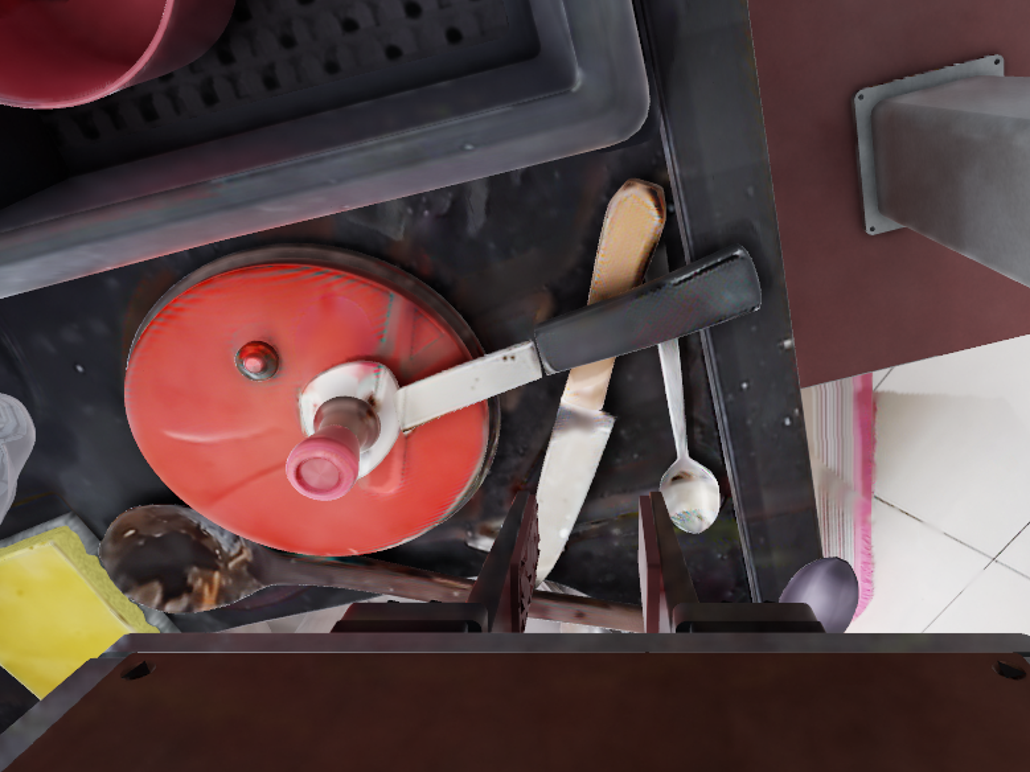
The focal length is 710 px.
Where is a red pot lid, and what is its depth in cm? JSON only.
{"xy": [377, 362], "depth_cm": 32.0}
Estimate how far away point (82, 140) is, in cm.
29.6
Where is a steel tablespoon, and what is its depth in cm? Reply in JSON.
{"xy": [681, 488], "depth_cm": 39.7}
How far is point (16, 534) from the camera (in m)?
0.385
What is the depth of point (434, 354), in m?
0.331
